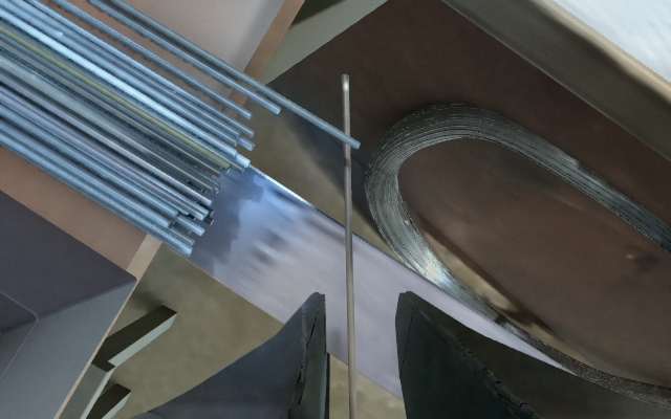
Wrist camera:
What is the depth value of the thin rod seen at column 91, row 132? Tell me briefly. -> Estimated at 4.9 inches.
Identify whichever of the surface at column 39, row 300 and the surface at column 76, row 354 lies farther from the camera. Answer in a sentence. -> The surface at column 76, row 354 is farther.
Which is the more distant of the surface at column 243, row 119 and the surface at column 107, row 265? Tell me briefly. -> Farther: the surface at column 243, row 119
Work out how far the surface at column 398, row 201 is from the camera's viewpoint. Answer in a sentence. -> The surface at column 398, row 201 sits about 40.1 inches away.
